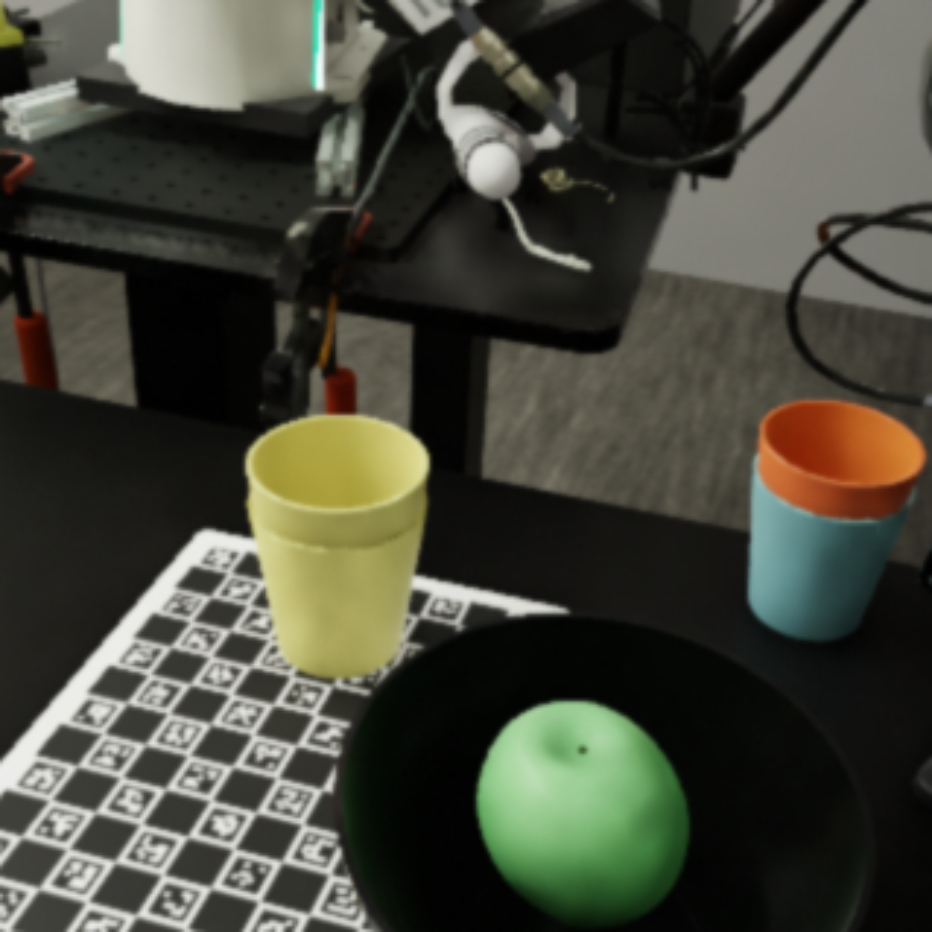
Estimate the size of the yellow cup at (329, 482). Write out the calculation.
Actual size ≈ 7.4 cm
Endpoints: (248, 482), (426, 482)
Apparent size = 426 − 248 = 178 px
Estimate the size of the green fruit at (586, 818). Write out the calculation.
Actual size ≈ 7.9 cm
Endpoints: (501, 733), (664, 896)
Apparent size = √((664 − 501)² + (896 − 733)²) = 231 px
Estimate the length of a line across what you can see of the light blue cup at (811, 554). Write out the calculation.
Actual size ≈ 6.3 cm
Endpoints: (751, 540), (881, 570)
Apparent size = √((881 − 751)² + (570 − 540)²) = 133 px
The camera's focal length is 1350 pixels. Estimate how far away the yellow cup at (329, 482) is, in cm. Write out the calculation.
Depth = focal length × actual size / apparent size = 1350 × 7.4 / 178 = 56.1 cm
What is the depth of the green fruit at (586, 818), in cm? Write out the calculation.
Depth = focal length × actual size / apparent size = 1350 × 7.9 / 231 = 46.2 cm
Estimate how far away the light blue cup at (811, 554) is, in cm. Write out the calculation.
Depth = focal length × actual size / apparent size = 1350 × 6.3 / 133 = 63.9 cm
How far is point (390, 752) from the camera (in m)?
0.490
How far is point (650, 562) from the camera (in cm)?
71.5
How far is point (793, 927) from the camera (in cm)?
46.7
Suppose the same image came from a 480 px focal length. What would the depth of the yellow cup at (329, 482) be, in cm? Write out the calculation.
Depth = focal length × actual size / apparent size = 480 × 7.4 / 178 = 20.0 cm
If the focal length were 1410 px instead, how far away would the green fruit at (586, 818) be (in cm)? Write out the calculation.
Depth = focal length × actual size / apparent size = 1410 × 7.9 / 231 = 48.2 cm
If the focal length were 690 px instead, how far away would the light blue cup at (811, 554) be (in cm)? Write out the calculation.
Depth = focal length × actual size / apparent size = 690 × 6.3 / 133 = 32.7 cm
